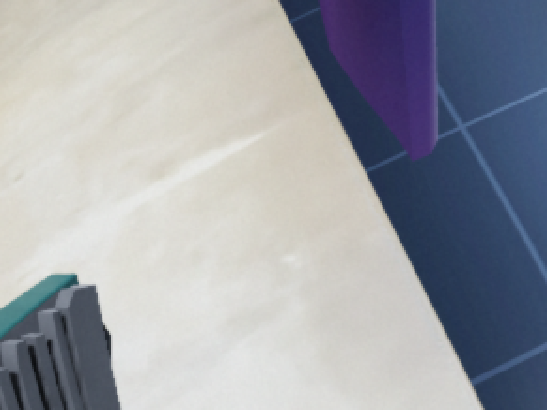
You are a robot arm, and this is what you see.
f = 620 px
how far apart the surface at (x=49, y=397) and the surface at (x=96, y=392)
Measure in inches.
0.5 inches.
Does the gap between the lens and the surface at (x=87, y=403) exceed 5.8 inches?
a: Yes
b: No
b
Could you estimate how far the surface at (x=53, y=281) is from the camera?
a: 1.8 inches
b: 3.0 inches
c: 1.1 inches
b
